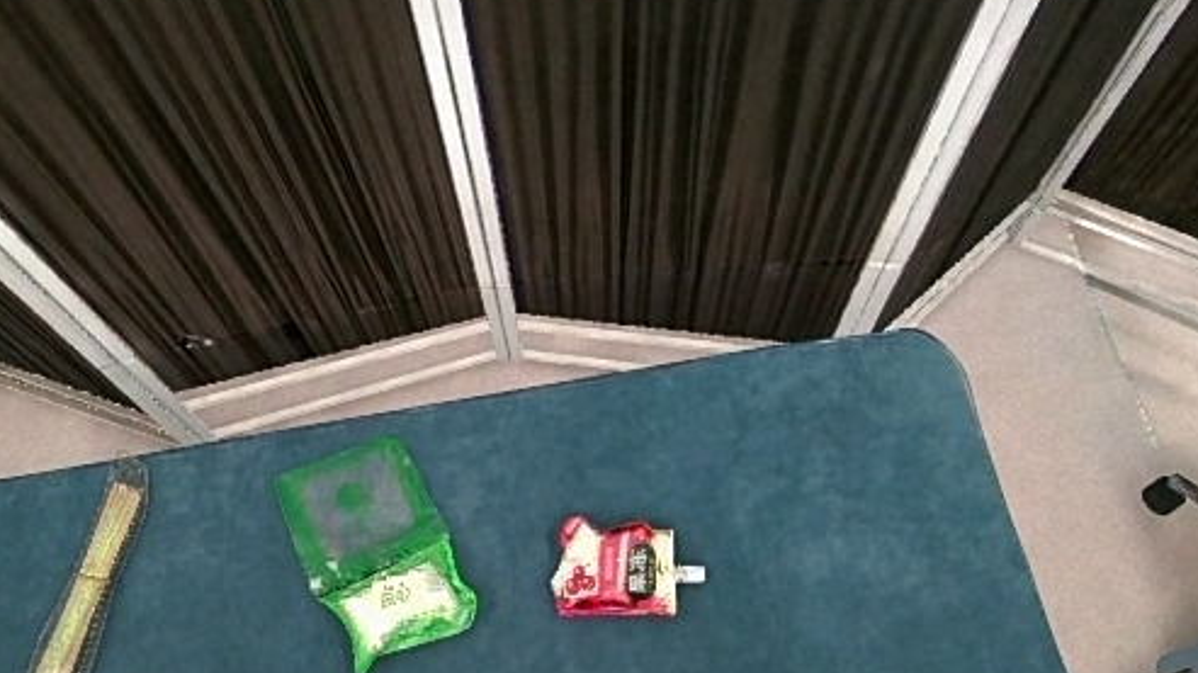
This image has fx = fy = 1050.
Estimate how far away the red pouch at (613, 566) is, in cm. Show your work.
True size: about 11.0 cm
Edge pixels: (558, 566), (679, 566)
Size in pixels = 679 - 558 = 121 px
Depth = focal length * true size / size in pixels = 1050 * 11.0 / 121 = 95.5 cm
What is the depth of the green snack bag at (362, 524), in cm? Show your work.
True size: about 20.3 cm
Edge pixels: (330, 456), (419, 643)
Size in pixels = sqrt((419 - 330)^2 + (643 - 456)^2) = 207 px
Depth = focal length * true size / size in pixels = 1050 * 20.3 / 207 = 103.0 cm
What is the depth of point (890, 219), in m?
1.294
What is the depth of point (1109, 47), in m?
1.360
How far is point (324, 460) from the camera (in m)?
1.021
